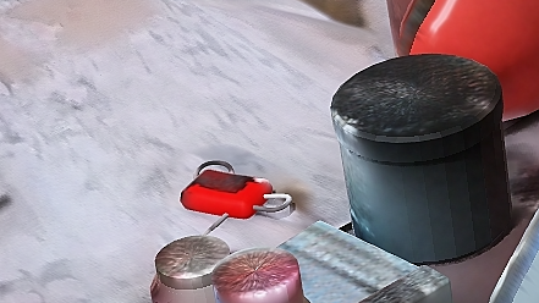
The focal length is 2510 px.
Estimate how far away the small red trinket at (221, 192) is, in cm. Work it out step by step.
Physical span ≈ 5.7 cm
Edges: (183, 206), (266, 178)
Span in the image = √((266 - 183)² + (206 - 178)²) = 88 px
Distance = focal length × physical span / span in the image = 2510 × 5.7 / 88 = 162.6 cm
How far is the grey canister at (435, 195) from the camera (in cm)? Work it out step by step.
Physical span ≈ 10.1 cm
Edges: (349, 208), (509, 185)
Span in the image = √((509 - 349)² + (208 - 185)²) = 162 px
Distance = focal length × physical span / span in the image = 2510 × 10.1 / 162 = 156.5 cm
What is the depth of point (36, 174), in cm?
171.6
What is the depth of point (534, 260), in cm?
138.0
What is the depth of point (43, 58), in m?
1.854
